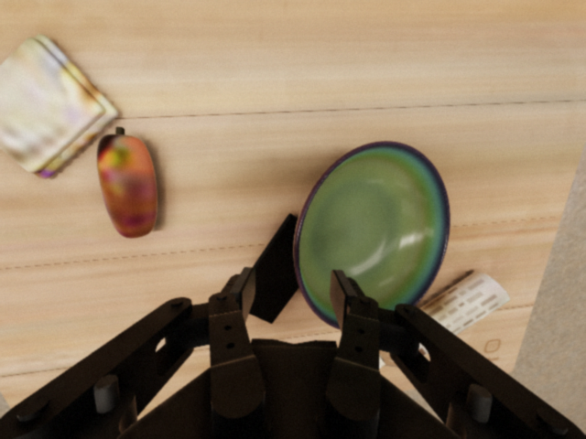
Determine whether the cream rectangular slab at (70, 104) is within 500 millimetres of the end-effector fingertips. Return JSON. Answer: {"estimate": true}
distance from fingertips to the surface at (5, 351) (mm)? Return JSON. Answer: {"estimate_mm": 414}
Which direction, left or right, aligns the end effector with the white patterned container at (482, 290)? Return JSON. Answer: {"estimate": "right"}
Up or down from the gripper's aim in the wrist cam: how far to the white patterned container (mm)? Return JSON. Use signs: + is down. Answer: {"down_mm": 76}
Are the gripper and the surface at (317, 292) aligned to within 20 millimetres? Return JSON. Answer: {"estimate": false}
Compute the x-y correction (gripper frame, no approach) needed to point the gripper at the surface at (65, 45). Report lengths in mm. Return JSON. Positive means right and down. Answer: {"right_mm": -209, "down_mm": -191}
